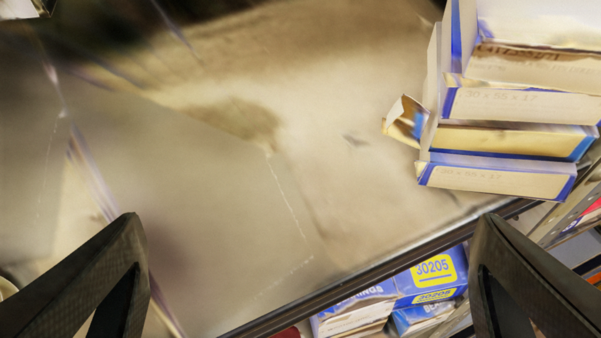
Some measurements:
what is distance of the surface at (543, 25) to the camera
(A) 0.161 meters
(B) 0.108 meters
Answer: A
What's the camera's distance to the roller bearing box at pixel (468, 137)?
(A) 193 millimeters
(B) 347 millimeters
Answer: A
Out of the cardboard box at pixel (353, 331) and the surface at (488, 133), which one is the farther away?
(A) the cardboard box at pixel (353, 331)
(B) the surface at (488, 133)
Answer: A
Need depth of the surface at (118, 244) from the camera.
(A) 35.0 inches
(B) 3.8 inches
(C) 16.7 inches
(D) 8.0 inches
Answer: B
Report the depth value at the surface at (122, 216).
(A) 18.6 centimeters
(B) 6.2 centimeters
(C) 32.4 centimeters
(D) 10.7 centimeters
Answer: D
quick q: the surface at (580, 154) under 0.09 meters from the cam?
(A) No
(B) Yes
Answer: A
